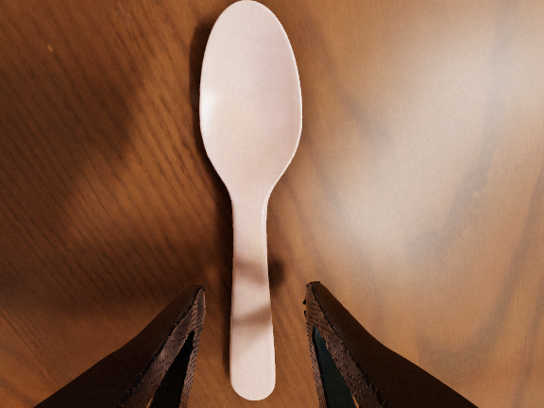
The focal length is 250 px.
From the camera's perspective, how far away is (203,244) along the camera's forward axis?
10.3 cm

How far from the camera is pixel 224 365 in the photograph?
126mm

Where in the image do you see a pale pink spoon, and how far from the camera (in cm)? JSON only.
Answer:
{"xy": [263, 136], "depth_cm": 8.7}

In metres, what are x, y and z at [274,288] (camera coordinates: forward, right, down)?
(0.113, 0.000, 0.038)

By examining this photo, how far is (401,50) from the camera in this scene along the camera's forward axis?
3.39 inches

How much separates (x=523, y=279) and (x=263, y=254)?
12.0 centimetres

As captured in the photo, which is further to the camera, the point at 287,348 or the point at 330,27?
the point at 287,348

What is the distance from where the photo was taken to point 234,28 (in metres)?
0.070

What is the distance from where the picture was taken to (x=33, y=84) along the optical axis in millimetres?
78

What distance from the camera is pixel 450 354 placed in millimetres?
135

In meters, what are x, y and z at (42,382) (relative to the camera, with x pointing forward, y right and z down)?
(0.121, -0.118, 0.091)

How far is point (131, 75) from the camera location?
0.080 m

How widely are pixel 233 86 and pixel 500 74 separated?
9.0cm

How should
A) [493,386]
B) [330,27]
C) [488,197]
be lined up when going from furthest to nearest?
1. [493,386]
2. [488,197]
3. [330,27]

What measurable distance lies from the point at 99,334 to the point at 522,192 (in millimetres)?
192

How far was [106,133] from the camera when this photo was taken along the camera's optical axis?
8.6cm

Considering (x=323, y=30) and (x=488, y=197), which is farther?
(x=488, y=197)

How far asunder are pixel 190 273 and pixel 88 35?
92 mm
